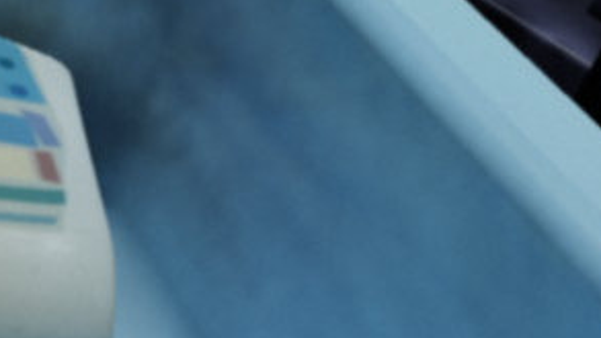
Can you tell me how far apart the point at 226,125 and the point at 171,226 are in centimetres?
1.8

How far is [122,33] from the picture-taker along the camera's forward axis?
0.628 ft

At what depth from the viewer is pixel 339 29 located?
0.510 feet

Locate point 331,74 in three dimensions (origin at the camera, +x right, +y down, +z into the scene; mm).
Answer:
(3, -11, 156)

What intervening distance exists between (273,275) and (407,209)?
0.024m

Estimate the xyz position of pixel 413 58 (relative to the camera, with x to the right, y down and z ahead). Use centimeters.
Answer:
(1.2, -1.2, 14.7)

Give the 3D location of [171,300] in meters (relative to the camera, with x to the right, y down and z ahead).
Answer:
(-0.017, 0.017, 0.179)

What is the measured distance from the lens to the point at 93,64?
0.195 m

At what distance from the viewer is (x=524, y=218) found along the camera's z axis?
0.131m

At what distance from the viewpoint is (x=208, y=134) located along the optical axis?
0.176m

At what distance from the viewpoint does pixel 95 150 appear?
0.647ft

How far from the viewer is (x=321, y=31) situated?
0.519 feet

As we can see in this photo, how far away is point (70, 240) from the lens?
152mm

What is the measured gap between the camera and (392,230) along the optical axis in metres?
0.146

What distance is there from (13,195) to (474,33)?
0.056 meters
